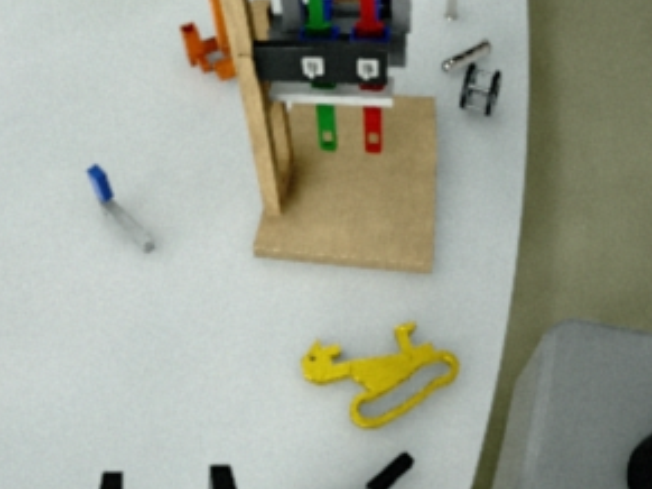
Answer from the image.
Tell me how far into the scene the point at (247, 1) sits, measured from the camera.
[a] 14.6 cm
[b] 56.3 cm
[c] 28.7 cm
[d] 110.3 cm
c

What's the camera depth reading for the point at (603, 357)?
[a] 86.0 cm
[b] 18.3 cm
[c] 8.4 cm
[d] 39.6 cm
a

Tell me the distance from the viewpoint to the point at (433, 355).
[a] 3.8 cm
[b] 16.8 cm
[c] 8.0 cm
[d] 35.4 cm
d

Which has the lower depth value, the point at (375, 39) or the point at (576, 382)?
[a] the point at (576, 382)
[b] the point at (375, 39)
b

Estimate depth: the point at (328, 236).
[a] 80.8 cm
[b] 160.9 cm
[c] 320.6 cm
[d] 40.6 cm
d

